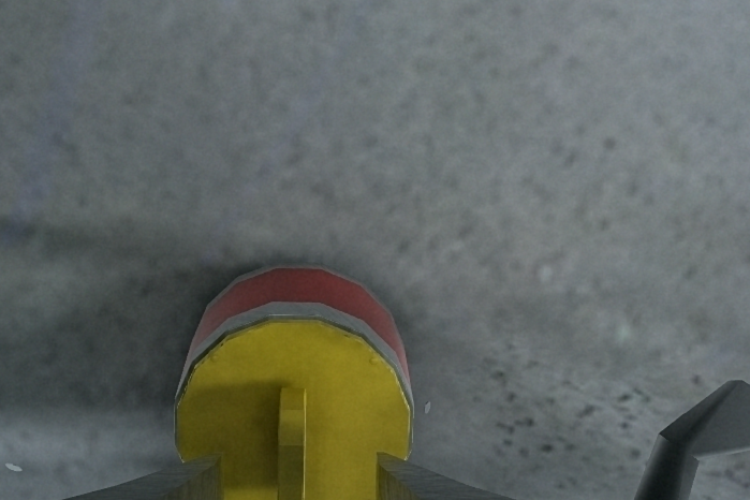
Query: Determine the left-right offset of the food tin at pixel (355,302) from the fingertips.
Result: It's 11 mm right.
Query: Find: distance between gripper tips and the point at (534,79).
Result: My estimate: 101 mm.
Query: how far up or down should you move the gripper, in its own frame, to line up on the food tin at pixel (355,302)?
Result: Shift 18 mm up to line up.
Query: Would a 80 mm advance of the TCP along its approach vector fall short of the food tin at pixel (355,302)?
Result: No.
